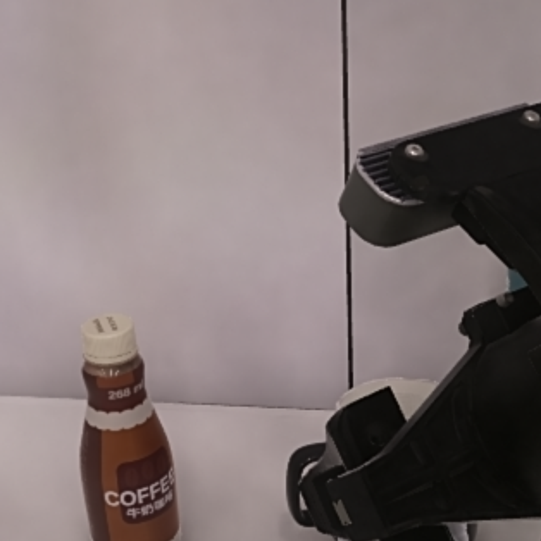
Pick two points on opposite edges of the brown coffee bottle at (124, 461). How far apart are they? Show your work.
Real size ≈ 5.7 cm
Edges: (79, 467), (171, 455)
Size in pixels = √((171 − 79)² + (467 − 455)²) = 93 px
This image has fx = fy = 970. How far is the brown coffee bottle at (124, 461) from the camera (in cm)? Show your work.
Depth = focal length × real size / size in pixels = 970 × 5.7 / 93 = 59.5 cm
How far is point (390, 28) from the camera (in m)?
0.626
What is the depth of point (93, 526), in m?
0.612
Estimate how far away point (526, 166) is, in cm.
27.2
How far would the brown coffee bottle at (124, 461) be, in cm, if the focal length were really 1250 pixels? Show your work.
Depth = focal length × real size / size in pixels = 1250 × 5.7 / 93 = 76.6 cm
